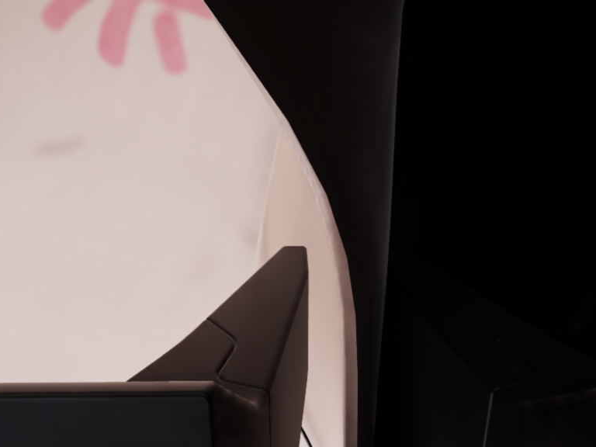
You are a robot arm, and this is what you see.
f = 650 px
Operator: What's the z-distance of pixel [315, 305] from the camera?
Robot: 0.134 m or so.
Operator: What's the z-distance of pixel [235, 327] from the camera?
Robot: 0.076 m or so.
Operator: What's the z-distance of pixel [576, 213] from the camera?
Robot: 0.178 m or so.
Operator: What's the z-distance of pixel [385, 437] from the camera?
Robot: 0.158 m or so.
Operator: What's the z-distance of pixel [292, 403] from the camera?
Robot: 0.083 m or so.
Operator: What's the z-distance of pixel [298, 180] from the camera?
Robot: 0.146 m or so.
